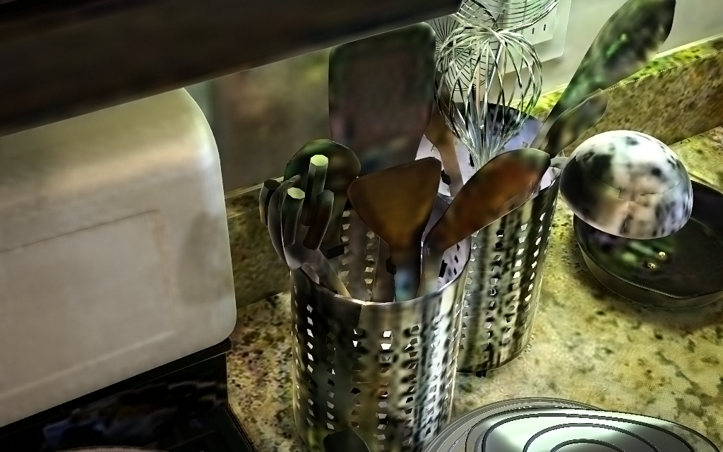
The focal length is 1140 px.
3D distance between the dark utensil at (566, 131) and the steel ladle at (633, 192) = 102 millimeters
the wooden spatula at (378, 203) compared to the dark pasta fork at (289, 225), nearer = the dark pasta fork
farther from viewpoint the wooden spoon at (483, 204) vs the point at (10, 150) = the wooden spoon at (483, 204)
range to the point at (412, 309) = 714 millimeters
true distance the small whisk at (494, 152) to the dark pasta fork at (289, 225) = 226 millimeters
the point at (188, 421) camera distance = 840 millimeters
